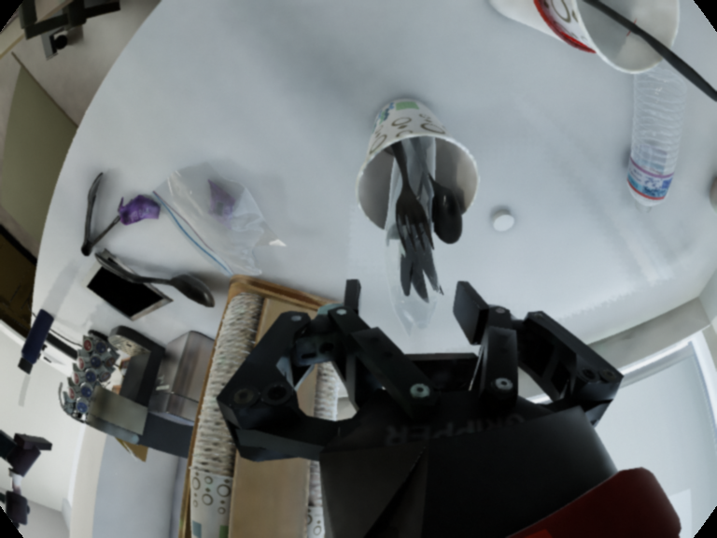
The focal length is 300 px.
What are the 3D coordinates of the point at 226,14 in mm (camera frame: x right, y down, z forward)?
(-117, -226, 175)

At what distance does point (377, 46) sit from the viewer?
207mm

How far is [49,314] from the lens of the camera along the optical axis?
73.5cm

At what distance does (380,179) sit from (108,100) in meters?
0.336

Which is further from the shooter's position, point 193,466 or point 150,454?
point 150,454

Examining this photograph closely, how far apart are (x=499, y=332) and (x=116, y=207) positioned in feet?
1.675

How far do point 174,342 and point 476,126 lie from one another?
84.6cm

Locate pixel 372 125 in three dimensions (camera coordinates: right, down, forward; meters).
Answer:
(0.013, -0.142, 0.270)

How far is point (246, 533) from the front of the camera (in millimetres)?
234

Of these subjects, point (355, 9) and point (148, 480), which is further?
point (148, 480)

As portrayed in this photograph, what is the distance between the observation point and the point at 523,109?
0.780 feet

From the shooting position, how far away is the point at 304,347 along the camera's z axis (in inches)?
4.62

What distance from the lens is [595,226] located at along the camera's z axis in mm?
345

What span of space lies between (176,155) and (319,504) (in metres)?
0.481

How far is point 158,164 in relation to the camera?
0.297 metres

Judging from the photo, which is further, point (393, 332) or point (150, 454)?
point (150, 454)

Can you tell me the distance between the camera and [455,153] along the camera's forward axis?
0.724 ft
